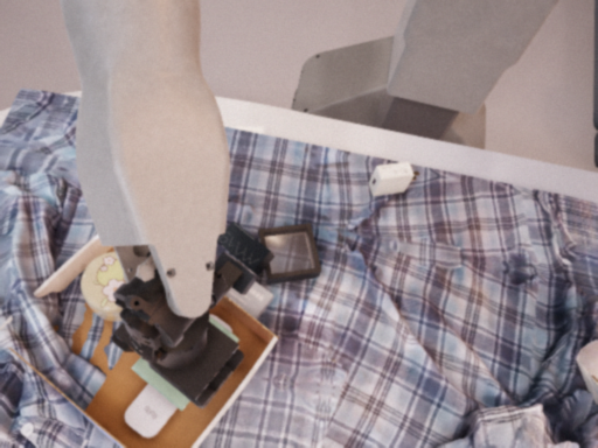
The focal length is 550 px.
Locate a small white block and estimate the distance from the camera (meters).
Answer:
[388, 177], 0.743 meters

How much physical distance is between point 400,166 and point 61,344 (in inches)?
18.78

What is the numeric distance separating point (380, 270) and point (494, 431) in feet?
0.757

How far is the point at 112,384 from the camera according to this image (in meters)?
0.613

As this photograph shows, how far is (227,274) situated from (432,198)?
0.367m

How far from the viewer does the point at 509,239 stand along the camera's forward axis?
77.6cm

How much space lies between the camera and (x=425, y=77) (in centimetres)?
90.4

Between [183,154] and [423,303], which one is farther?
[423,303]

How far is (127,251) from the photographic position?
0.446 metres

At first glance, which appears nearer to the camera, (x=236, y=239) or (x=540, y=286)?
(x=236, y=239)

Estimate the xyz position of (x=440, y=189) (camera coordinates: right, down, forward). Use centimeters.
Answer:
(20.7, -5.0, 80.1)

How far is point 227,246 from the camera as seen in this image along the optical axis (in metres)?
0.689

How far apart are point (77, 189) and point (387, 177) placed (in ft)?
1.343

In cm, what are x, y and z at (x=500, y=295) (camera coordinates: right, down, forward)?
(26.9, 9.6, 73.4)

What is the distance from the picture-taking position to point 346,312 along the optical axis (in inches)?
27.23

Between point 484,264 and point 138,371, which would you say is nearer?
point 138,371

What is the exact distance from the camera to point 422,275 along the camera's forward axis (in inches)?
28.81

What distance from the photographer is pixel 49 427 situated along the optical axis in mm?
568
